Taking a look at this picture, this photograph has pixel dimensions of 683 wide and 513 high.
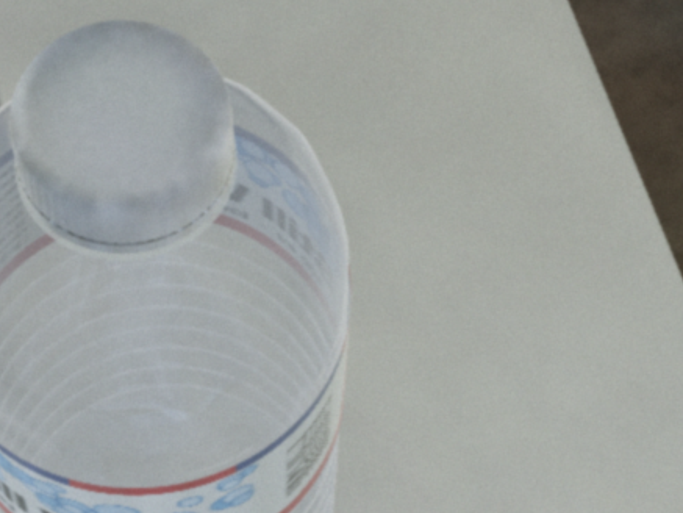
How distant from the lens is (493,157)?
0.530 m

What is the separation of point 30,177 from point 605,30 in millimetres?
1131

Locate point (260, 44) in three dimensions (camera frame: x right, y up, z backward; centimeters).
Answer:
(-1.9, 4.9, -54.1)

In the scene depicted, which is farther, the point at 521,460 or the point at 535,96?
the point at 535,96

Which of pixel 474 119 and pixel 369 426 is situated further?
pixel 474 119

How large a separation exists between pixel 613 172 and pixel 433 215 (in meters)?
0.043

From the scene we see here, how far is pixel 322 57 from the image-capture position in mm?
540

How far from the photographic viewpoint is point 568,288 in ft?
1.694

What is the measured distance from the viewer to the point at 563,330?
0.512 meters

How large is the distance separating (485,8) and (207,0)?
0.065 m

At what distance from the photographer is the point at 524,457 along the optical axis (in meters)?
0.499

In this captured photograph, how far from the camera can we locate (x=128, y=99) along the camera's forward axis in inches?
12.31

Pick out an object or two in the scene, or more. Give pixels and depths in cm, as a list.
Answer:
- water bottle [77,410]: 33.2 cm

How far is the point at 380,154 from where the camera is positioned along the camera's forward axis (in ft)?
1.738

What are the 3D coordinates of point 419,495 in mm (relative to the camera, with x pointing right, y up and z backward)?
(16, -50, -495)

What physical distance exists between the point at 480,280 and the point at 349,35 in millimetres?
69

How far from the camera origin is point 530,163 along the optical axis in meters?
0.530
